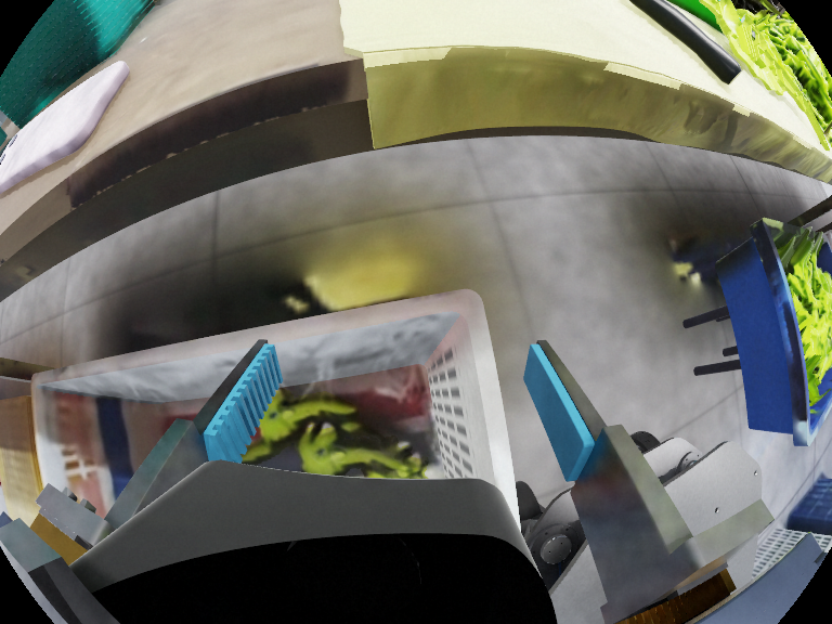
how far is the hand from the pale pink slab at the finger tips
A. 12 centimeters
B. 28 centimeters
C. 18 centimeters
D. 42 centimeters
C.
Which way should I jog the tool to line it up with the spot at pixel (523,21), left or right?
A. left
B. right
B.
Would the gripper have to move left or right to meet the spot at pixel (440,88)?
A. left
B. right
B.
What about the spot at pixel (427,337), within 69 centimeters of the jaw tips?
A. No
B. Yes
B.
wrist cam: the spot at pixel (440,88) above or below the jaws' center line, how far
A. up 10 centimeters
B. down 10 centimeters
A.
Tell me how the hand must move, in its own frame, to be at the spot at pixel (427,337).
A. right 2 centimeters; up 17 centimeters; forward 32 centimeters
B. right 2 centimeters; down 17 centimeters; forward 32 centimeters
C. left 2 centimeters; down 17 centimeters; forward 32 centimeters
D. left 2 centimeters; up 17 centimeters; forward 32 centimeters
B.
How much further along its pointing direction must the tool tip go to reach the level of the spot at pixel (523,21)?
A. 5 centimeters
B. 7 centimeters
A.
